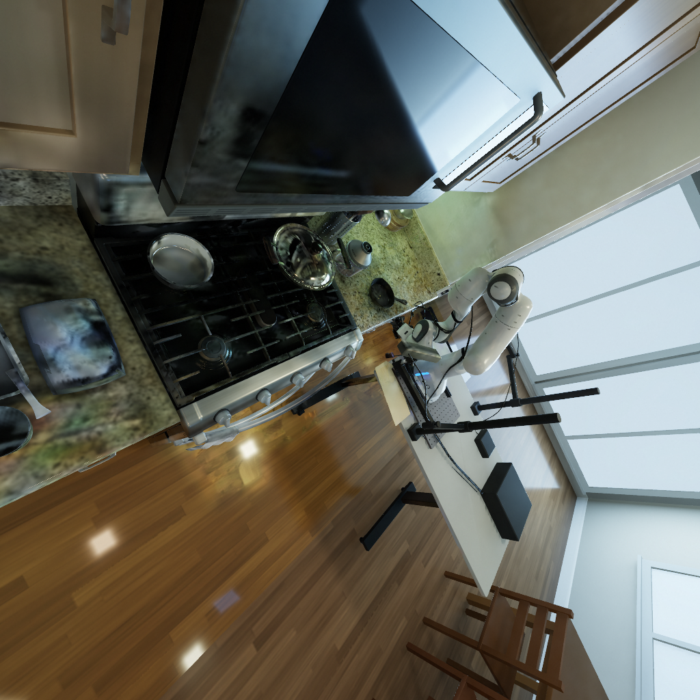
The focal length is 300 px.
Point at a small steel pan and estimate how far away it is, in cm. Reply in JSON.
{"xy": [184, 268], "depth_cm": 90.7}
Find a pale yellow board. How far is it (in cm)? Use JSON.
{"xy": [395, 394], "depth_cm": 142.2}
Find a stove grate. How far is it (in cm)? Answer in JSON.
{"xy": [153, 350], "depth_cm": 80.9}
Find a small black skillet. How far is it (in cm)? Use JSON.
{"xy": [384, 296], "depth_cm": 151.8}
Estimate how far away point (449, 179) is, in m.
0.804
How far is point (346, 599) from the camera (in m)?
1.900
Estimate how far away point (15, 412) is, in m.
0.568
